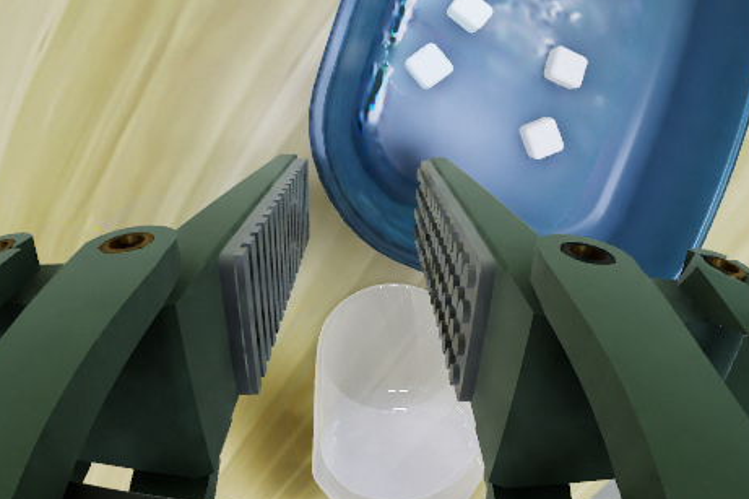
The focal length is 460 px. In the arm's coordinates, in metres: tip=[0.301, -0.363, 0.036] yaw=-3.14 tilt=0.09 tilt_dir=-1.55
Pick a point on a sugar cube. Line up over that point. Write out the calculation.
Sugar cube: pixel (478, 13)
Spot straight below the gripper: (364, 165)
Error right in the picture ~ 0.047 m
Error up in the picture ~ 0.071 m
Picture right, in the arm's axes = (cos(yaw), sin(yaw)) = (cos(-3.14), sin(-3.14)) = (-1.000, -0.002)
Picture up, in the arm's axes = (-sin(yaw), cos(yaw)) = (0.002, -1.000)
Move = error right * picture right + error up * picture up = 0.047 * (-1.000, -0.002) + 0.071 * (0.002, -1.000) = (-0.047, -0.071) m
New position = tip + move = (0.301, -0.363) + (-0.047, -0.071) = (0.254, -0.434) m
Distance to move = sqrt((-0.047)**2 + (-0.071)**2) = 0.085 m
Lined up before the move (within 0.02 m)? 0.085 >= 0.02, so no
